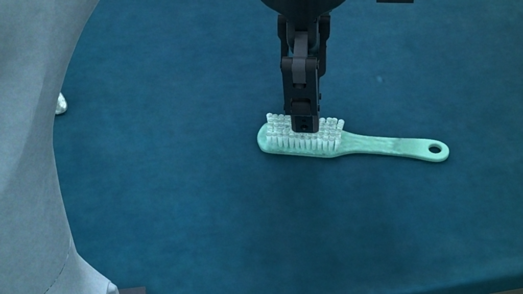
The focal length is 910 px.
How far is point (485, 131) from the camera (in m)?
0.793
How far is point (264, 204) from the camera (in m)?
0.740
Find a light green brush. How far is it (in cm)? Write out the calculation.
Position in the image: (323, 145)
Edges: (258, 132), (446, 146)
Size in the image = √((446 - 258)² + (146 - 132)²) = 189 px
Real size ≈ 16.1 cm
Distance from the camera = focal length · real size / size in the image = 910 · 16.1 / 189 = 77.5 cm
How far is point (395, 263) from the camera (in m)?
0.696
